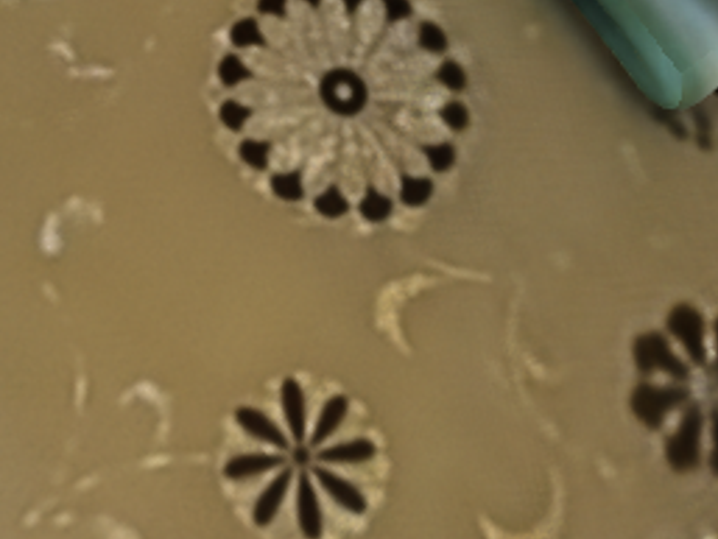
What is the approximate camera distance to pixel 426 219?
0.427 metres

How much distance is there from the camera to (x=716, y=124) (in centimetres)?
46.6

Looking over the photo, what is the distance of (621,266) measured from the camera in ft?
1.451

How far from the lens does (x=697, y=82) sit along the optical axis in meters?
0.448

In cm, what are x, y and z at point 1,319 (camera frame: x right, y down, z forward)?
(-8.0, 1.2, 38.0)

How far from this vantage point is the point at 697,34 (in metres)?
0.449

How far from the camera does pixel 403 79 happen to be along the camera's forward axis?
437 millimetres

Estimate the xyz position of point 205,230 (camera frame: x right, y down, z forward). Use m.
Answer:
(-0.036, -0.009, 0.405)

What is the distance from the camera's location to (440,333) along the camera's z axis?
1.373ft

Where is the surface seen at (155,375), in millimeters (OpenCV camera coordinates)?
(-46, 24, 389)

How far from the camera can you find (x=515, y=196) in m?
0.438

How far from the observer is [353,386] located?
0.406m
